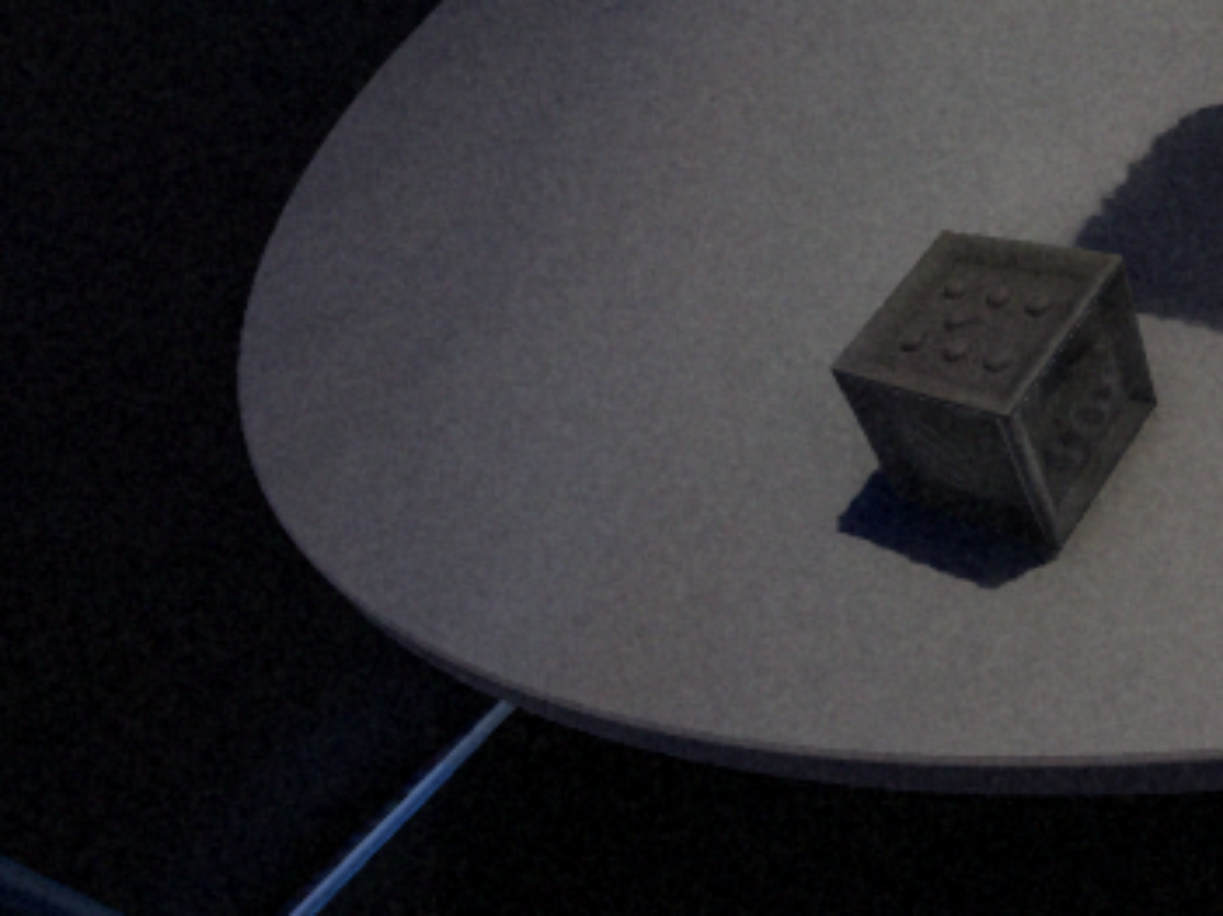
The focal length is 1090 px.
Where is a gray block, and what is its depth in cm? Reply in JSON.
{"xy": [998, 356], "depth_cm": 25.8}
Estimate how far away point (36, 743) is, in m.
1.019
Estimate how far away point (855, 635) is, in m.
0.288
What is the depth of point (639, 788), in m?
1.195
